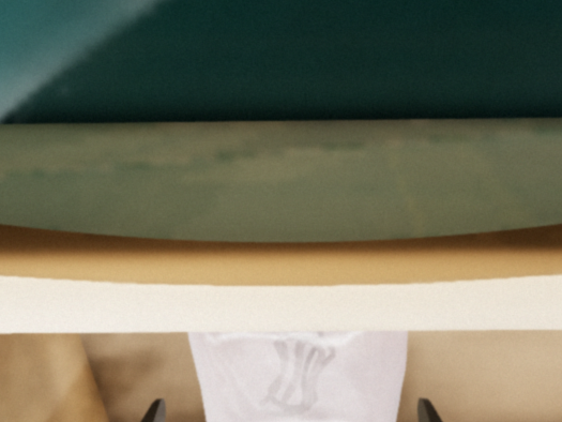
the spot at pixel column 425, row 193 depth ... 6.9 cm
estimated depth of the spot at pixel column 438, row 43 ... 8.6 cm
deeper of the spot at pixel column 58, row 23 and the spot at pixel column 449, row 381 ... the spot at pixel column 449, row 381
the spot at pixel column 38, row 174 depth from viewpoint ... 7.7 cm
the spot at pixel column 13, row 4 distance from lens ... 8.5 cm
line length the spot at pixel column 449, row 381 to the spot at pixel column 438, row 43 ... 9.4 cm
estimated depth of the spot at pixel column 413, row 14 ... 8.4 cm
